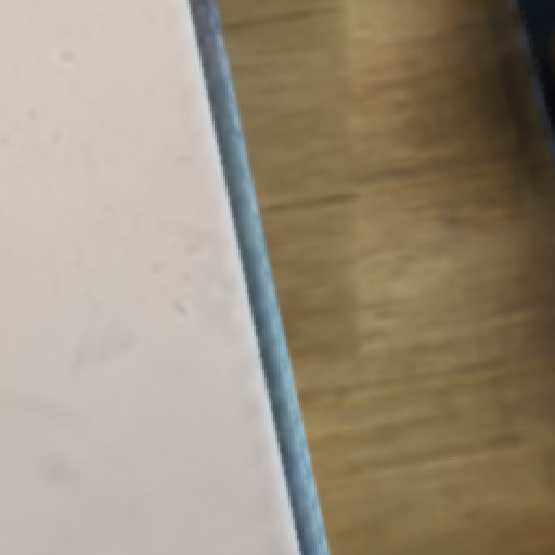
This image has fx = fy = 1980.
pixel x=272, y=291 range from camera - 41 cm
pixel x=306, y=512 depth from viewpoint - 39 cm
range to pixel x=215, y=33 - 42 cm
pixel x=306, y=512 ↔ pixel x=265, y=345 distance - 3 cm
